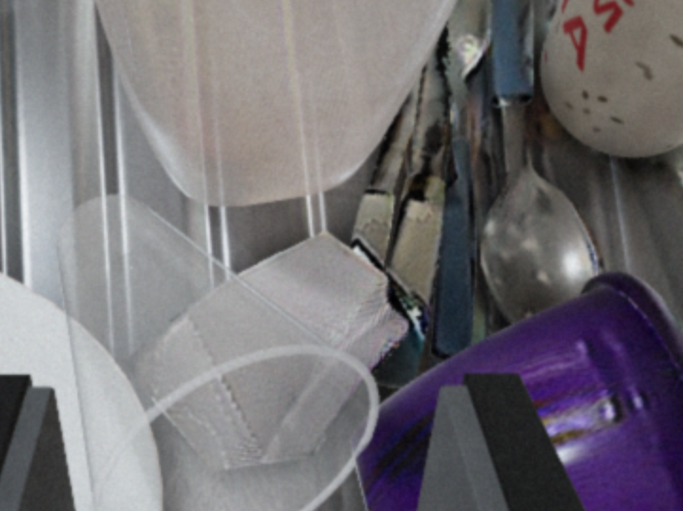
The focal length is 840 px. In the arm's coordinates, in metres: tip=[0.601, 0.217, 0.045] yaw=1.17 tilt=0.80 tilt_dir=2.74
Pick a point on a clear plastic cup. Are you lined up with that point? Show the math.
Clear plastic cup: pixel (140, 299)
Going straight down, the gripper lands at: (242, 468)
Offset right in the picture: about -0.024 m
Offset up in the picture: about 0.040 m
Picture right, in the arm's axes = (cos(yaw), sin(yaw)) = (cos(1.17), sin(1.17)) = (0.390, 0.921)
Picture up, in the arm's axes = (-sin(yaw), cos(yaw)) = (-0.921, 0.390)
Move = offset right * picture right + offset up * picture up = -0.024 * (0.390, 0.921) + 0.040 * (-0.921, 0.390) = (-0.046, -0.007) m
Goal = tip + move = (0.601, 0.217) + (-0.046, -0.007) = (0.555, 0.210) m
Length of the move = sqrt((-0.046)^2 + (-0.007)^2) = 0.047 m
Lined up (within 0.02 m)? 0.047 >= 0.02, so no
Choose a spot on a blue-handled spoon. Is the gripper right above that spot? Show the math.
Blue-handled spoon: pixel (536, 231)
Going straight down, the gripper lands at: (242, 468)
Offset right in the picture: about 0.097 m
Offset up in the picture: about 0.077 m
Picture right, in the arm's axes = (cos(yaw), sin(yaw)) = (cos(1.17), sin(1.17)) = (0.390, 0.921)
Picture up, in the arm's axes = (-sin(yaw), cos(yaw)) = (-0.921, 0.390)
Move = offset right * picture right + offset up * picture up = 0.097 * (0.390, 0.921) + 0.077 * (-0.921, 0.390) = (-0.033, 0.119) m
Goal = tip + move = (0.601, 0.217) + (-0.033, 0.119) = (0.568, 0.336) m
Length of the move = sqrt((-0.033)^2 + 0.119^2) = 0.123 m
Lined up (within 0.02 m)? 0.123 >= 0.02, so no
